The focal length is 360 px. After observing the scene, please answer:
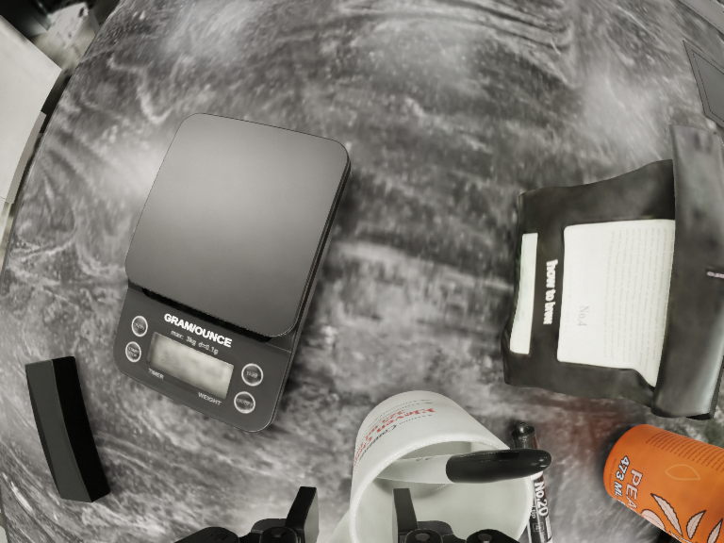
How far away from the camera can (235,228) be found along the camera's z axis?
0.208 meters

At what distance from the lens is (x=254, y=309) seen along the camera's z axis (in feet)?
0.662

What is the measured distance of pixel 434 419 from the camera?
0.494 ft

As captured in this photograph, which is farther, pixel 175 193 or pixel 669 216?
pixel 175 193

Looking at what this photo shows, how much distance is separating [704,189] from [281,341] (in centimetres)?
23.5

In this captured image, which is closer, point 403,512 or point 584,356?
point 403,512

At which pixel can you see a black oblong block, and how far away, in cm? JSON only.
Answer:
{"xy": [65, 401], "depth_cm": 19.9}

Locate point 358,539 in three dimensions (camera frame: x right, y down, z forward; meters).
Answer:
(-0.001, 0.113, 0.122)

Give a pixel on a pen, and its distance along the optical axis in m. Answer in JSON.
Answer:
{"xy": [408, 468], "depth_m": 0.162}

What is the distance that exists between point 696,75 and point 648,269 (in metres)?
0.388

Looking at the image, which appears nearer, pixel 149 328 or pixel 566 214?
pixel 566 214

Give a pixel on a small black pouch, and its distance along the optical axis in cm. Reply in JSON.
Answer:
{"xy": [619, 273], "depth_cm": 15.8}

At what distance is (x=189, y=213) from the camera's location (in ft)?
0.688

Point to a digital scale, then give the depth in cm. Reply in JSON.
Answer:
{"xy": [205, 264], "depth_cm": 20.5}

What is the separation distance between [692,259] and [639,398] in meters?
0.075

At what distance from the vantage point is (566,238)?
0.604 feet

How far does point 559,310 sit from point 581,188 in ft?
0.238

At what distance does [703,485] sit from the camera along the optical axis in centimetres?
11.0

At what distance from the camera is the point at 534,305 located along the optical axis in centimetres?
19.6

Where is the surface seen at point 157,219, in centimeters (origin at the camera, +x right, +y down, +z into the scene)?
(-13.5, -3.5, 21.0)

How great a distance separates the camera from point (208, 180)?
0.697 ft
